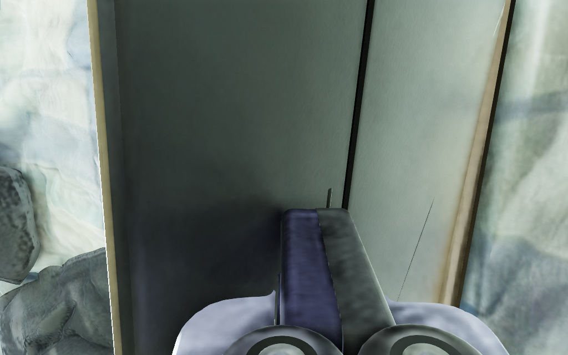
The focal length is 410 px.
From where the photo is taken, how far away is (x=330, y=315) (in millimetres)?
45

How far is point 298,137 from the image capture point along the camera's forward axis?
0.076m

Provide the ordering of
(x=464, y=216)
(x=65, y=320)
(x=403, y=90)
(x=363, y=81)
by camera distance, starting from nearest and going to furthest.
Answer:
(x=363, y=81) → (x=403, y=90) → (x=464, y=216) → (x=65, y=320)

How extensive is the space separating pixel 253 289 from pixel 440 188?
13.6 centimetres

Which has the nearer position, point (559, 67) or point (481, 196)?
point (559, 67)

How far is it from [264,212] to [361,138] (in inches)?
1.51

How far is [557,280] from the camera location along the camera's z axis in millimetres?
216

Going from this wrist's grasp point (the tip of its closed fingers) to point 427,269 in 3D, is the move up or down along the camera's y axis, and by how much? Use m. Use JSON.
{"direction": "down", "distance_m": 0.031}

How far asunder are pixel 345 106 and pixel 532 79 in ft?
0.567

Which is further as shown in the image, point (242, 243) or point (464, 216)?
point (464, 216)

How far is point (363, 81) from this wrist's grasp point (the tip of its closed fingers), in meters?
0.041

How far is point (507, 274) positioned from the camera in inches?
9.60

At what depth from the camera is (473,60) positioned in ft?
0.592

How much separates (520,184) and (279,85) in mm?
203

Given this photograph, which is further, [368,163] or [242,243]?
[368,163]

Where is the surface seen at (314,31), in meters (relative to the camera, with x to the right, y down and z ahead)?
(0.005, -0.025, 0.072)

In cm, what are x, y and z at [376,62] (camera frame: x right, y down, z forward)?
(2.2, -2.7, 9.6)

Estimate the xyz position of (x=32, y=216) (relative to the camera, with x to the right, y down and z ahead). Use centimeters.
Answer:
(-39.7, 6.2, 65.1)

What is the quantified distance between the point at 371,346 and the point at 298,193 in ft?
0.153

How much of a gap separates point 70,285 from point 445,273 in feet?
1.603

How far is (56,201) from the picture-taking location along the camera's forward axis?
1.946ft

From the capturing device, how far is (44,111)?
1.738 ft

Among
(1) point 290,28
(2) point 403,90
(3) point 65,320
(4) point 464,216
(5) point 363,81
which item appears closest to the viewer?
(1) point 290,28

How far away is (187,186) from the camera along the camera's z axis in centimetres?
5.6

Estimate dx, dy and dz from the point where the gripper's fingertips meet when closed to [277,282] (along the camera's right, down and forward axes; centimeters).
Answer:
(-0.7, 0.5, 0.2)

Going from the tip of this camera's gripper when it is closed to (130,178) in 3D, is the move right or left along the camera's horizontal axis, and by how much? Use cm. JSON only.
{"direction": "left", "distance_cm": 2.4}

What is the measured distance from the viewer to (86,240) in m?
0.616
